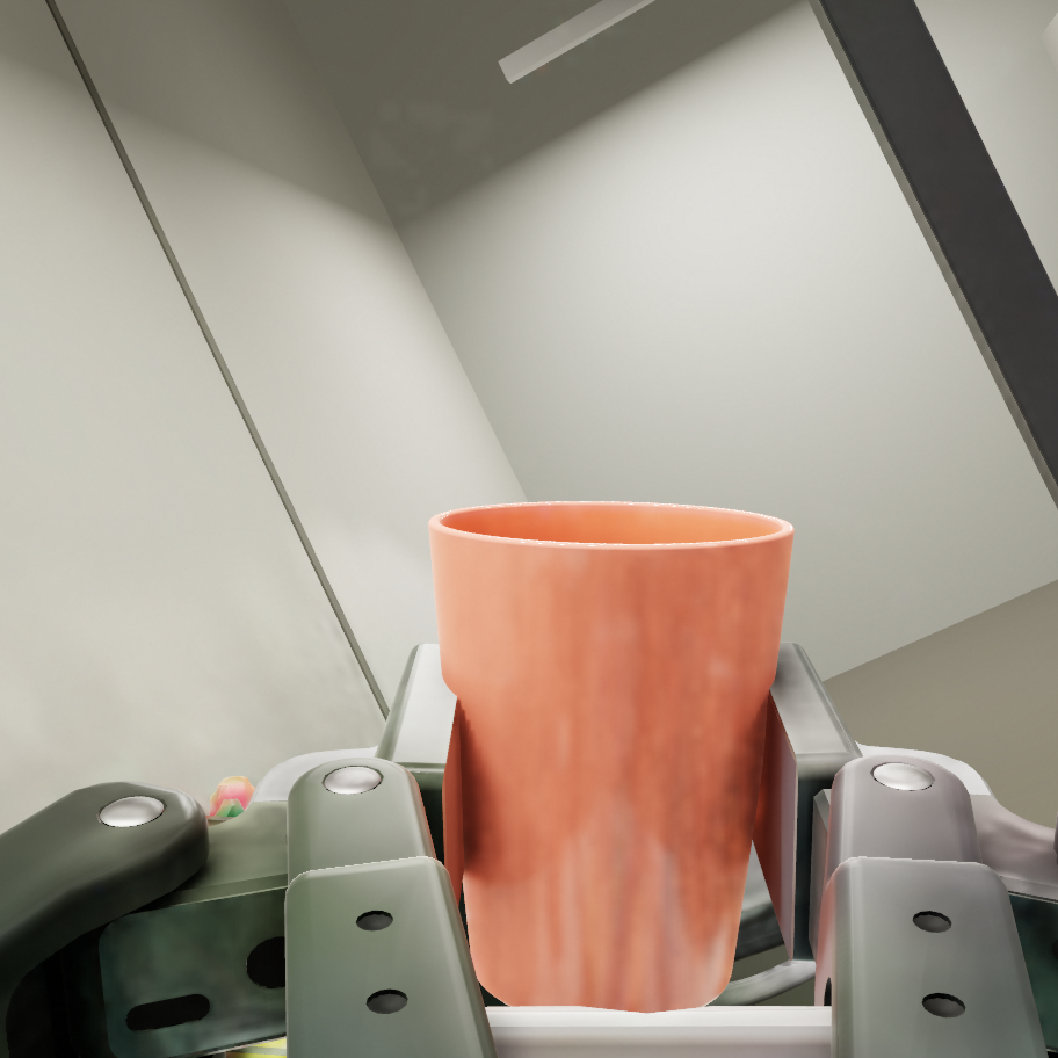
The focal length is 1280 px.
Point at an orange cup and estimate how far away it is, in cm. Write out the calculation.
Location: (620, 896)
Edge pixels: (460, 748), (763, 764)
Size in the image = √((763 − 460)² + (764 − 748)²) = 303 px
Physical size ≈ 3.3 cm
Distance = focal length × physical size ÷ size in the image = 1280 × 3.3 ÷ 303 = 13.9 cm
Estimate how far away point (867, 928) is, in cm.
8.3
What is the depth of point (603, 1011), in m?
0.086
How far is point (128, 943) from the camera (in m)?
0.104
